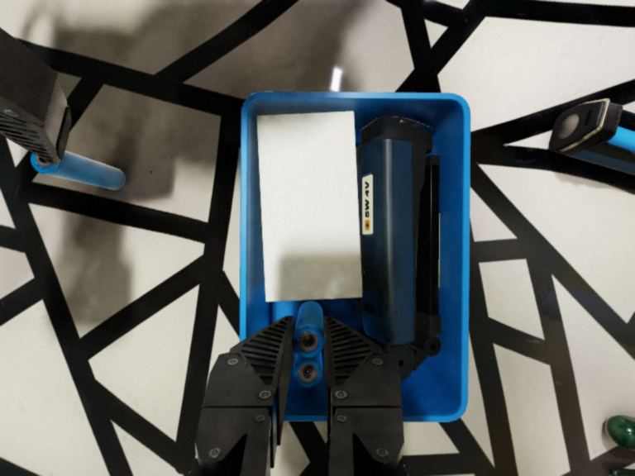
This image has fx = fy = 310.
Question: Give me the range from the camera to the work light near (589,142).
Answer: 9.0 inches

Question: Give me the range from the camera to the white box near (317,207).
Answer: 7.2 inches

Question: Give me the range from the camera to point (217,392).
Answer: 4.4 inches

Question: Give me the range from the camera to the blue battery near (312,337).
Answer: 6.8 inches

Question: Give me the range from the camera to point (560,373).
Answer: 10.2 inches

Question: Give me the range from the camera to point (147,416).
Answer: 10.2 inches

